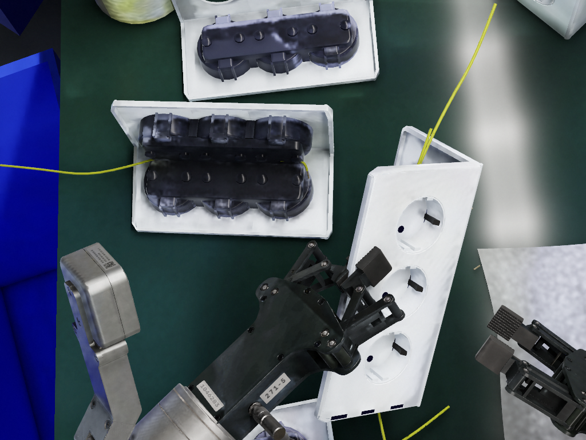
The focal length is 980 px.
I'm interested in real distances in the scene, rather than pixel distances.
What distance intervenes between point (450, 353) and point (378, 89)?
248 millimetres

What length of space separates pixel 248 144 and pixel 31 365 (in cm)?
91.7

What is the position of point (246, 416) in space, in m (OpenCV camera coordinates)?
(-0.028, 0.118, 0.586)

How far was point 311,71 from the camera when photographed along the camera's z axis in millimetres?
893

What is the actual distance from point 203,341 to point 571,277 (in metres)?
0.310

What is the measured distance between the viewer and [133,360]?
0.823m

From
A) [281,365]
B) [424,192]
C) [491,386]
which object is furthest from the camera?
[491,386]

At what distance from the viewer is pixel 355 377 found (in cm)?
65.2

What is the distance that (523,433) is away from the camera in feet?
2.526

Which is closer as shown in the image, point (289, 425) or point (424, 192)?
point (424, 192)

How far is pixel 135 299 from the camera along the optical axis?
2.757ft

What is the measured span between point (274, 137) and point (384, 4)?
201 millimetres

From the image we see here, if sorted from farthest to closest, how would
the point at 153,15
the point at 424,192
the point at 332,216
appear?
the point at 153,15
the point at 332,216
the point at 424,192

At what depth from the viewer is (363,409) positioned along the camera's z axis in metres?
0.667

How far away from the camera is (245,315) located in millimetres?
826

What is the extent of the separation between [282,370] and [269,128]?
0.887ft

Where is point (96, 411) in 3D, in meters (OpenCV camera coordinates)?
(-0.112, 0.109, 0.558)

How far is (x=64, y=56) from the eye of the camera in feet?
3.044

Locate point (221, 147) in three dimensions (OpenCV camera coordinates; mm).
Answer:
(-60, -60, 813)

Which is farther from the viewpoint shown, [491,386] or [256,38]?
[256,38]

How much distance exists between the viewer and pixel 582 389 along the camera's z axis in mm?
623

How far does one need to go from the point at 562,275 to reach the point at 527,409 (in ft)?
0.379
